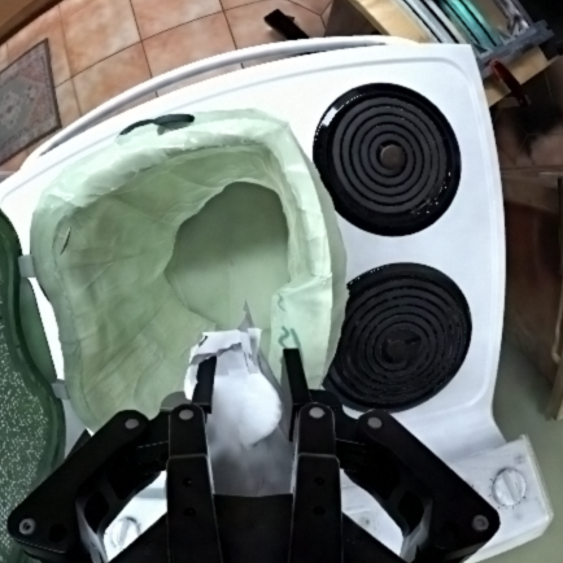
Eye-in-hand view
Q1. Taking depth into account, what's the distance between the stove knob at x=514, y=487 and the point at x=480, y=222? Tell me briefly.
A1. About 13.9 inches, straight-line.

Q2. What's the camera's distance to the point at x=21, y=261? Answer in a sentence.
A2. It's roughly 7.0 inches from the lens.

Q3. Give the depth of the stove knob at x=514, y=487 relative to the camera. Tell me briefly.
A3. Depth: 11.8 inches.

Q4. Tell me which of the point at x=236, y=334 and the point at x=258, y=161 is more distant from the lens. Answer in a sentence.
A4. The point at x=258, y=161 is deeper.

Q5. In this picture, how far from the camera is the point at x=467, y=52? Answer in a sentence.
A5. The depth is 12.5 inches.

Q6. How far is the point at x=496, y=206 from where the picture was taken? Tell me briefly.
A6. Close to 15.0 inches.

